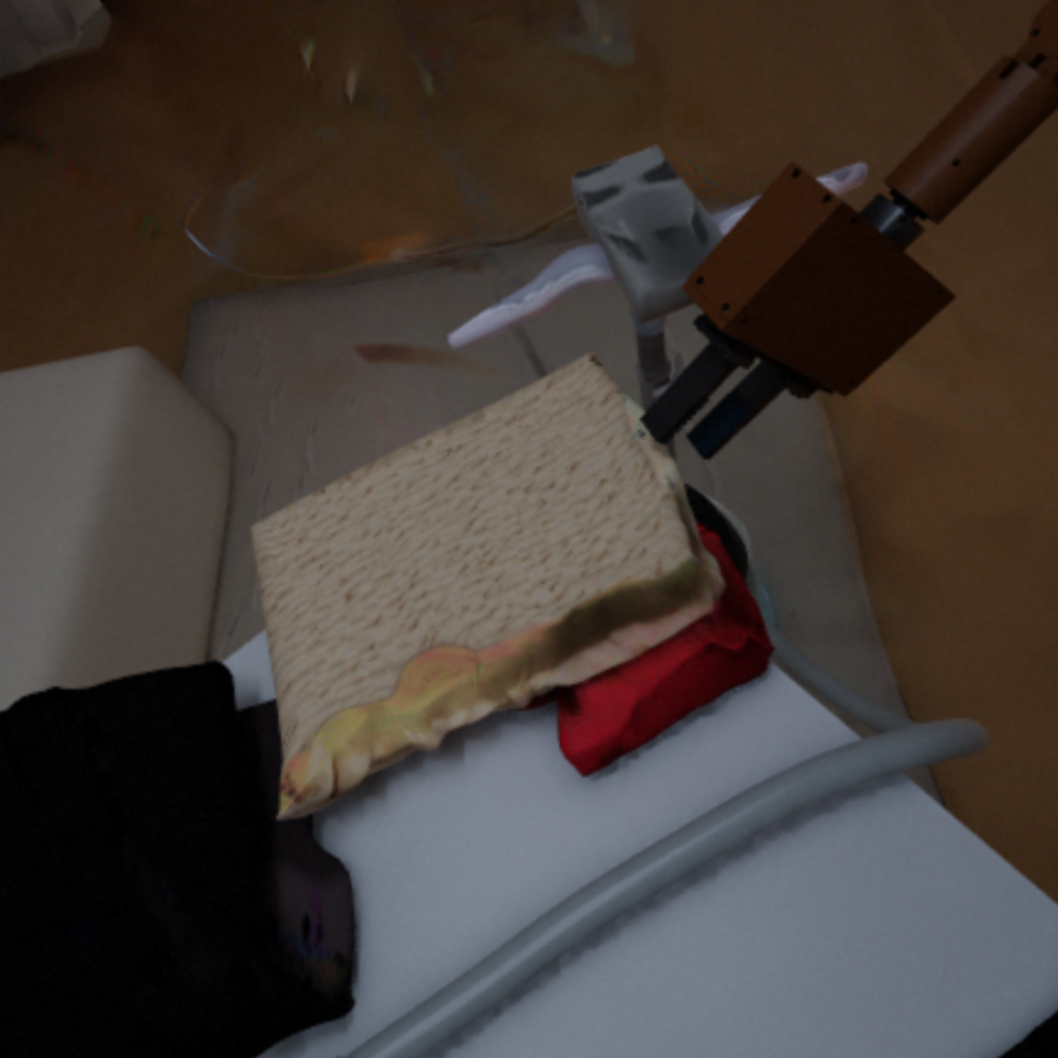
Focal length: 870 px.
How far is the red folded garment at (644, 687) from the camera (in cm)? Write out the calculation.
Actual span ≈ 17.4 cm
Opposite edges: (571, 764), (745, 583)
Apparent span = √((745 - 571)² + (764 - 583)²) = 251 px
Depth = focal length × actual span / apparent span = 870 × 17.4 / 251 = 60.3 cm
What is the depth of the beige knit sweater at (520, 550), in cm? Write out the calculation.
Actual span ≈ 30.8 cm
Opposite edges: (274, 674), (679, 471)
Apparent span = √((679 - 274)² + (674 - 471)²) = 453 px
Depth = focal length × actual span / apparent span = 870 × 30.8 / 453 = 59.2 cm
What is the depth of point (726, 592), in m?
0.587
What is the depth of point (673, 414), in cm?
56.5
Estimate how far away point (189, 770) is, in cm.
56.0
